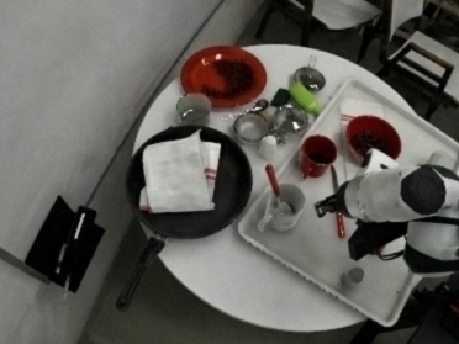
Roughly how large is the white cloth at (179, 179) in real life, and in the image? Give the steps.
Actual size ≈ 17.2 cm
Edge pixels: (177, 211), (182, 139)
Apparent size = √((182 − 177)² + (211 − 139)²) = 72 px
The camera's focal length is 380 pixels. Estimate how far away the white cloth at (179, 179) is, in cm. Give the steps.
Depth = focal length × actual size / apparent size = 380 × 17.2 / 72 = 90.8 cm
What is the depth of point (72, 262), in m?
0.957
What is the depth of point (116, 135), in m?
1.083
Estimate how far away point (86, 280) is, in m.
1.230
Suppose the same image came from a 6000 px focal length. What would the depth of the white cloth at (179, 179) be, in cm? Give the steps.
Depth = focal length × actual size / apparent size = 6000 × 17.2 / 72 = 1433.3 cm
